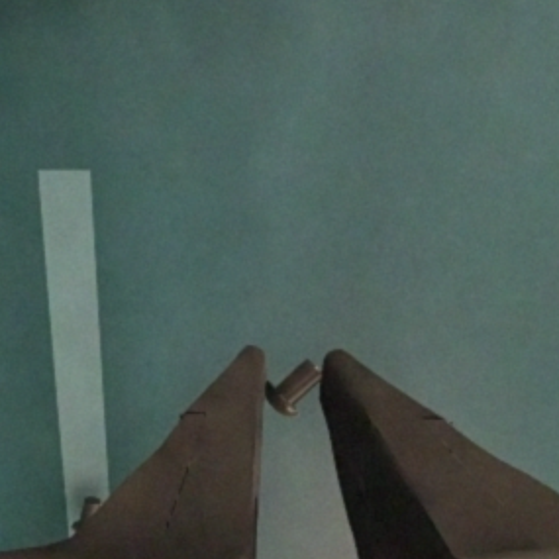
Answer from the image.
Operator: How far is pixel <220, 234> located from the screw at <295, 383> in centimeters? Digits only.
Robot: 5.4
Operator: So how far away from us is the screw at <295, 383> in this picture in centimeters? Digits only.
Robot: 13.0
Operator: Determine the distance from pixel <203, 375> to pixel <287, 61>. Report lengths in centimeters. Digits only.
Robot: 7.8
